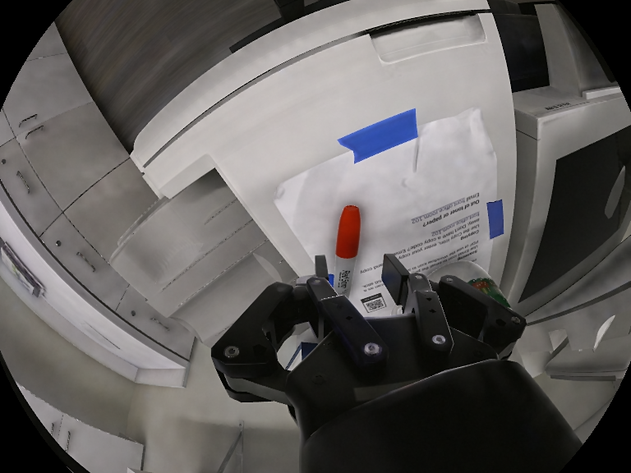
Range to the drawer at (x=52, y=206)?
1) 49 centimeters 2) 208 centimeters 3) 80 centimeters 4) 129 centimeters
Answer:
1
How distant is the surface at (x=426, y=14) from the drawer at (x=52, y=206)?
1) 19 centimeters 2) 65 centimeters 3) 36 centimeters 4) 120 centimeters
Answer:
4
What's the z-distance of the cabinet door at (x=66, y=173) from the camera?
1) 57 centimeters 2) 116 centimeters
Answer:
1
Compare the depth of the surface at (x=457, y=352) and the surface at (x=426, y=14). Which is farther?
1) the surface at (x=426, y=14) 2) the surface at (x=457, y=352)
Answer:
1
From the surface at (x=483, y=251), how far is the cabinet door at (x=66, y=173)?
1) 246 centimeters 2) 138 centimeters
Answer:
2
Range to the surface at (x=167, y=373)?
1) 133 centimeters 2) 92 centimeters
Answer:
2
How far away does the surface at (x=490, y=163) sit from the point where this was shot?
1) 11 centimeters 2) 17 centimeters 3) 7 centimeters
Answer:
2
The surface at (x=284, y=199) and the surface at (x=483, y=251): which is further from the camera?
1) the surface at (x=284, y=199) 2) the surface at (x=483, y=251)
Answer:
2
